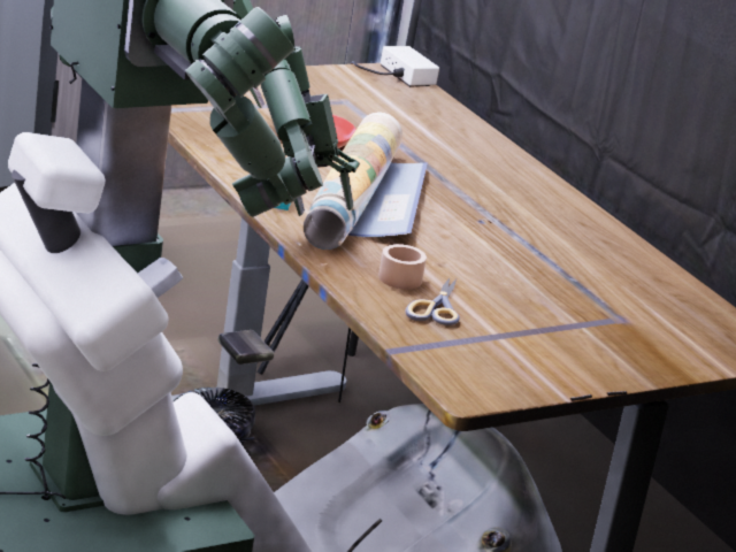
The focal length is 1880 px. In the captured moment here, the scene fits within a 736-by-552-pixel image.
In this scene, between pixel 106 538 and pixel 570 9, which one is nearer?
pixel 106 538

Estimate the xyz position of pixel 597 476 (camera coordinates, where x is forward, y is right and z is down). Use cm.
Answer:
(455.0, 55.6, 48.6)

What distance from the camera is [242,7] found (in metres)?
3.796

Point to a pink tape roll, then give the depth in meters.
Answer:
(399, 265), 3.309 meters

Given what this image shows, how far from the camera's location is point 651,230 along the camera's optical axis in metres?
3.779

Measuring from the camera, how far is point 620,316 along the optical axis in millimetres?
3360

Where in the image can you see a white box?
(424,71)

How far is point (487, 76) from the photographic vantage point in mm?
4242

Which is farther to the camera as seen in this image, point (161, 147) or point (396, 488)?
point (396, 488)

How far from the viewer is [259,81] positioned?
9.440 ft

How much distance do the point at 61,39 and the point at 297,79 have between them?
41.8 cm

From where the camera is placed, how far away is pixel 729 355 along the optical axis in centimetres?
328.3

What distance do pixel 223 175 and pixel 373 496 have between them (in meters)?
0.889

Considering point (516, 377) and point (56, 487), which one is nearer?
point (516, 377)

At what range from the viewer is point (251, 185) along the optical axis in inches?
123.37

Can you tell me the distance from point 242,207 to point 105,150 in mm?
384

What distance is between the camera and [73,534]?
11.401 ft

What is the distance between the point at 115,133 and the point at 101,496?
2.417ft

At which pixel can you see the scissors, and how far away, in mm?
[449,290], 3346 mm

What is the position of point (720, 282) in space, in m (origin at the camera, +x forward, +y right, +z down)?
(3.610, 0.678, 0.012)
